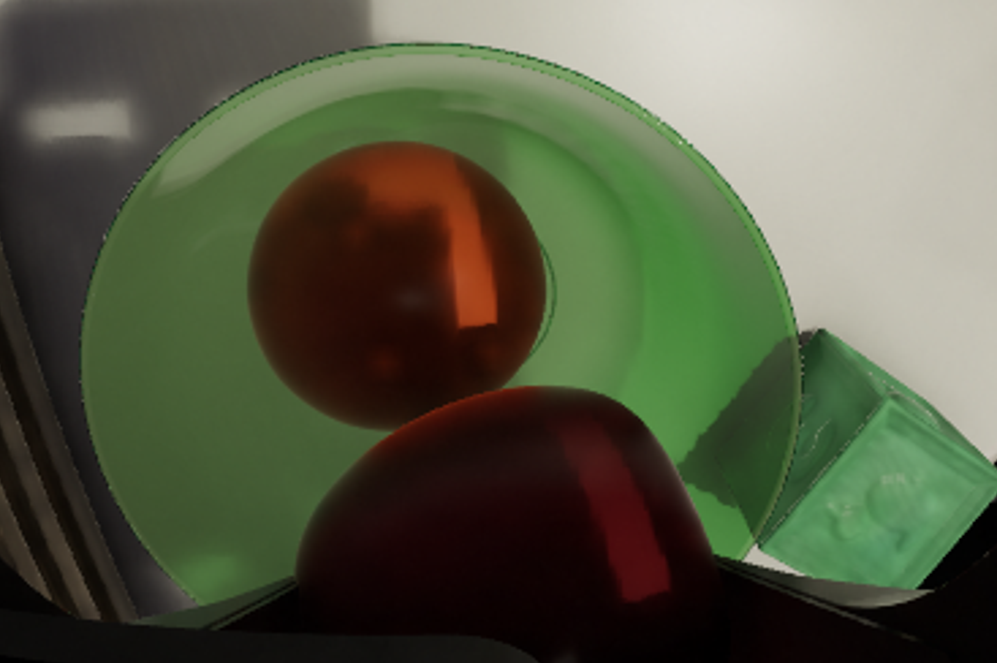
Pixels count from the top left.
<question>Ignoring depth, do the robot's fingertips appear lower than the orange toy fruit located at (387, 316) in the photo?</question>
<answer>yes</answer>
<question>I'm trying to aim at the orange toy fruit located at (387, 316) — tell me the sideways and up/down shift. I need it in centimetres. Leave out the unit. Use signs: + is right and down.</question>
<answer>[-2.2, -2.9]</answer>
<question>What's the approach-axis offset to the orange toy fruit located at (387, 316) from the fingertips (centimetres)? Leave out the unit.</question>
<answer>4.7</answer>
